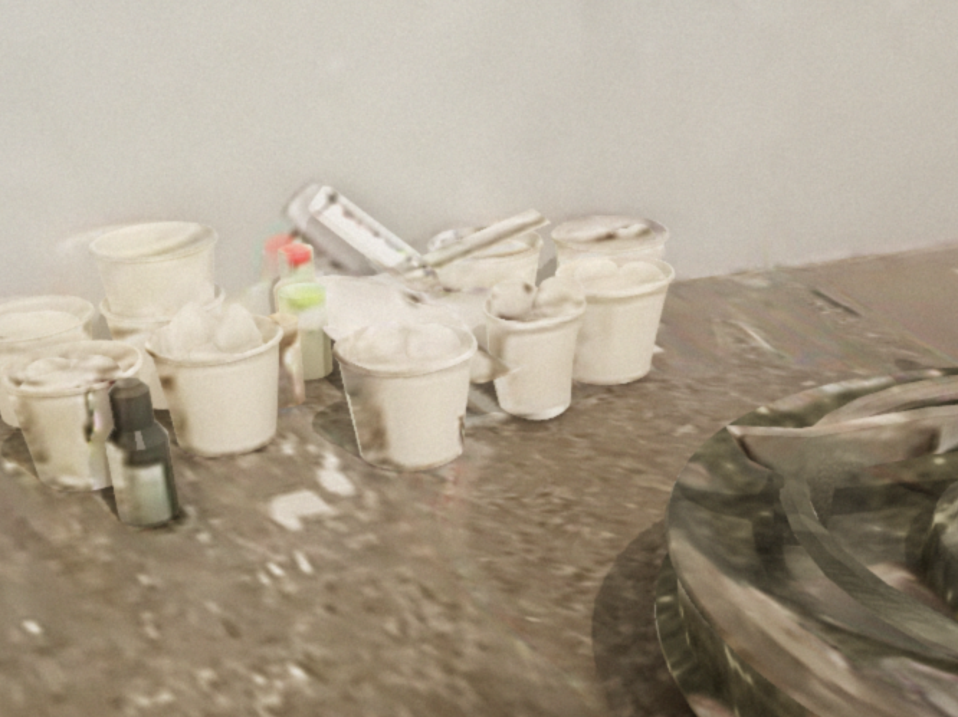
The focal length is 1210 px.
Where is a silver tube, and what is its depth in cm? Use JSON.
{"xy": [368, 230], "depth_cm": 61.4}
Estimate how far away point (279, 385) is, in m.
0.569
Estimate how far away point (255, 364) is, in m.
0.513
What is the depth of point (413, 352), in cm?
49.5
